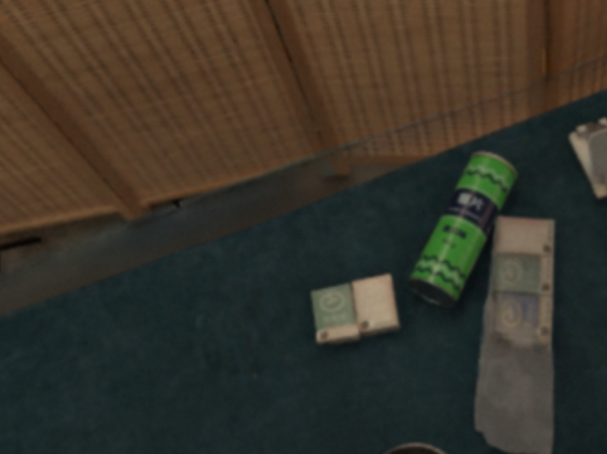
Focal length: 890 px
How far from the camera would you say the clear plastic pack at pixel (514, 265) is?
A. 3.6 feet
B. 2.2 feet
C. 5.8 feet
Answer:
A
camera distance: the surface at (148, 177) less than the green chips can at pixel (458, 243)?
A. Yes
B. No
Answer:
B
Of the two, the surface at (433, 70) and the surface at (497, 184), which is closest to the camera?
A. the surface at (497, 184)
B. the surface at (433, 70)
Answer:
A
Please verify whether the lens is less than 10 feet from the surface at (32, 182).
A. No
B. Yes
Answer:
B
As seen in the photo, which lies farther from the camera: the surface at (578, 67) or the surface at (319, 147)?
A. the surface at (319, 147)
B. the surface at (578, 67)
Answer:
A
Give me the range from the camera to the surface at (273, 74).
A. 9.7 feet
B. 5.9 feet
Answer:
B
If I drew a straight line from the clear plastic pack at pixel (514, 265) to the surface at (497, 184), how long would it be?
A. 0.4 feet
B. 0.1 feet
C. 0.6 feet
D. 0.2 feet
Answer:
A
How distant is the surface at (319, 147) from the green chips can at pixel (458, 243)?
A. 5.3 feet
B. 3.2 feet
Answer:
B
